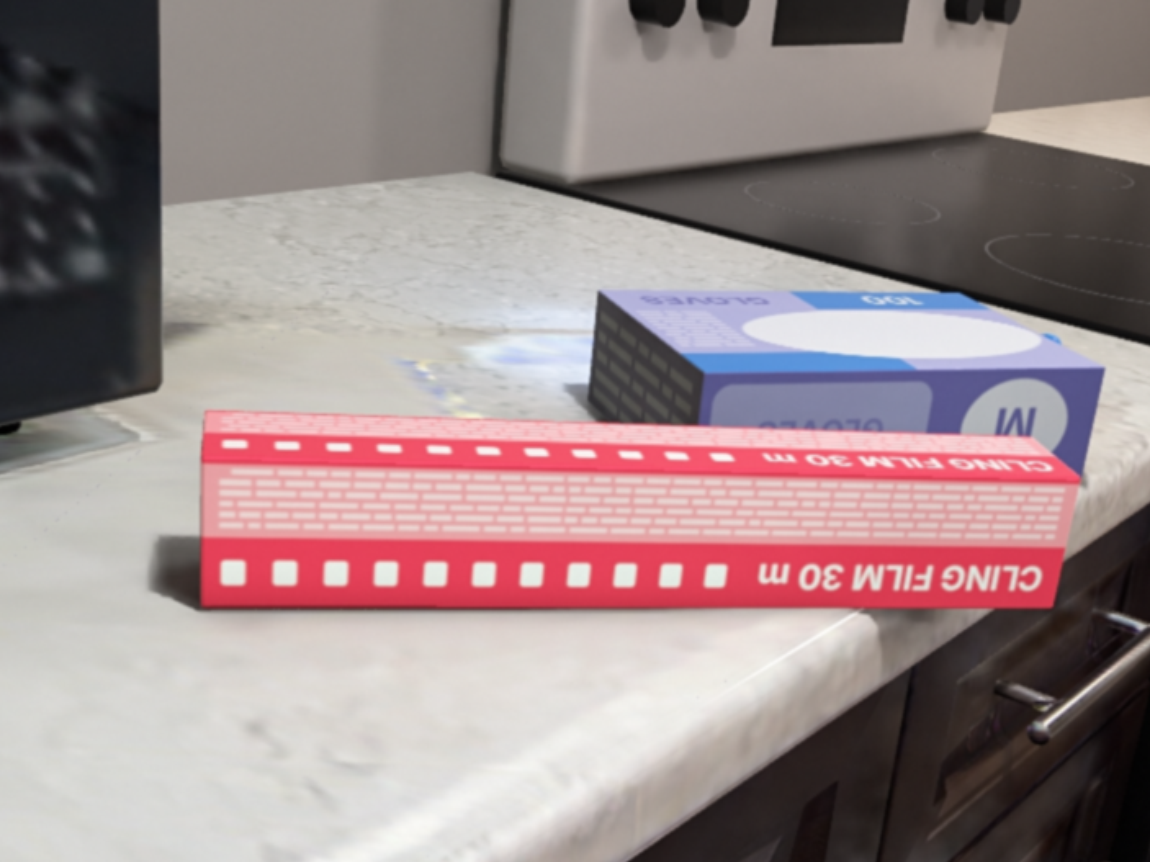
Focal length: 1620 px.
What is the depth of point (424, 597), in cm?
53.6
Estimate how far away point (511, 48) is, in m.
1.234
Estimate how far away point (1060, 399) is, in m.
0.717
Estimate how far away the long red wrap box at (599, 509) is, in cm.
55.5
